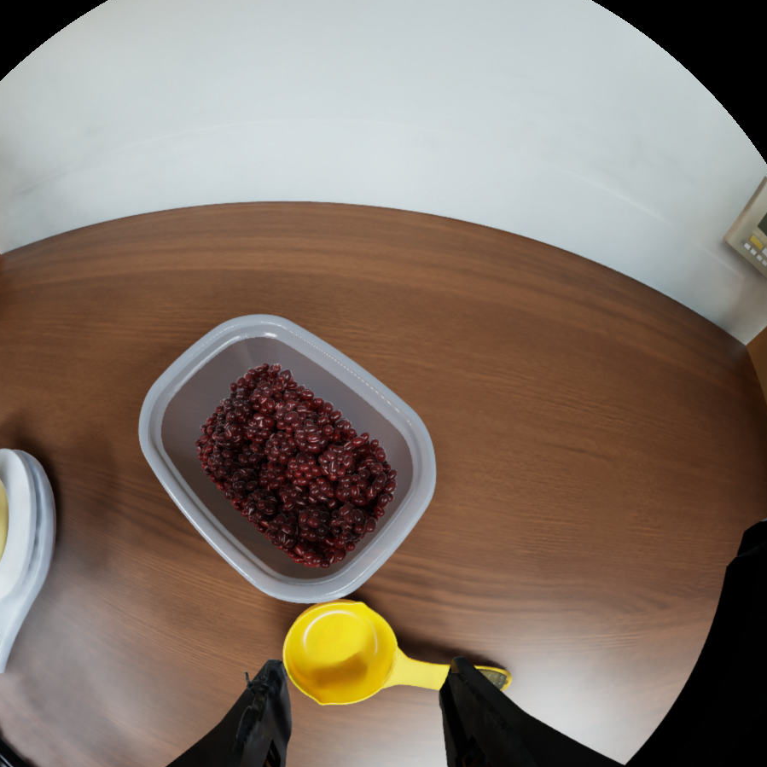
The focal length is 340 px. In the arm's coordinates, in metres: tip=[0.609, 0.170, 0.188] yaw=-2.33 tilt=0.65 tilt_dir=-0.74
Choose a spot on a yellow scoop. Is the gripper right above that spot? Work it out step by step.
Yellow scoop: at (338, 672)
Spot straight below the gripper: (359, 619)
Error right in the image ≈ -0.013 m
Error up in the image ≈ -0.037 m
Image right, in the arm's axes = (cos(yaw), sin(yaw)) = (cos(-2.33), sin(-2.33)) = (-0.688, -0.725)
Image up, in the arm's axes = (-sin(yaw), cos(yaw)) = (0.725, -0.688)
Move = error right × image right + error up × image up = -0.013 × (-0.688, -0.725) + (-0.037) × (0.725, -0.688) = (-0.018, 0.035) m
Goal = tip + move = (0.609, 0.170) + (-0.018, 0.035) = (0.591, 0.205) m
Distance to move = √((-0.018)² + 0.035²) = 0.039 m
Lined up (within 0.02 m)? 0.039 ≥ 0.02, so no
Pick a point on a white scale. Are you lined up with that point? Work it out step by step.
White scale: at (29, 481)
Spot straight below the gripper: (359, 619)
Error right in the image ≈ -0.273 m
Error up in the image ≈ 0.071 m
Image right, in the arm's axes = (cos(yaw), sin(yaw)) = (cos(-2.33), sin(-2.33)) = (-0.688, -0.725)
Image up, in the arm's axes = (-sin(yaw), cos(yaw)) = (0.725, -0.688)
Move = error right × image right + error up × image up = -0.273 × (-0.688, -0.725) + 0.071 × (0.725, -0.688) = (0.239, 0.149) m
Goal = tip + move = (0.609, 0.170) + (0.239, 0.149) = (0.848, 0.319) m
Distance to move = √(0.239² + 0.149²) = 0.282 m
Lined up (within 0.02 m)? 0.282 ≥ 0.02, so no
